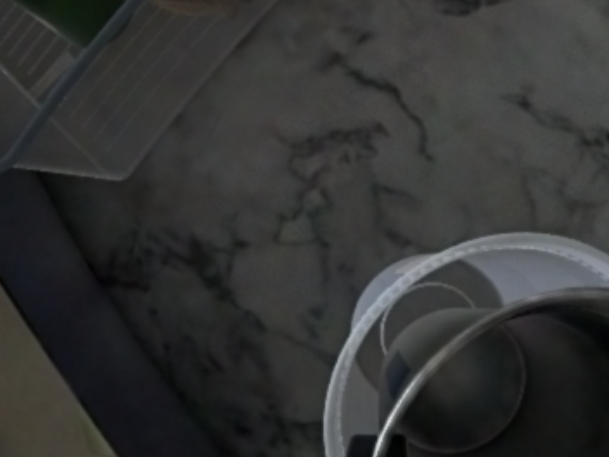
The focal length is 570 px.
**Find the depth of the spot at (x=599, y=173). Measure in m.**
0.287 m

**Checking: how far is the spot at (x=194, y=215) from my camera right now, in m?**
0.292 m

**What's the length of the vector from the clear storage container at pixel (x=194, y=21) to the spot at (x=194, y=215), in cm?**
10.7 cm

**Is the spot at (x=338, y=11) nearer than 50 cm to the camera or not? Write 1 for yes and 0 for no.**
1

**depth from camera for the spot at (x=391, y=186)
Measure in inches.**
11.4 in

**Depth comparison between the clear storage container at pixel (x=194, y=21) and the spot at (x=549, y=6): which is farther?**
the spot at (x=549, y=6)

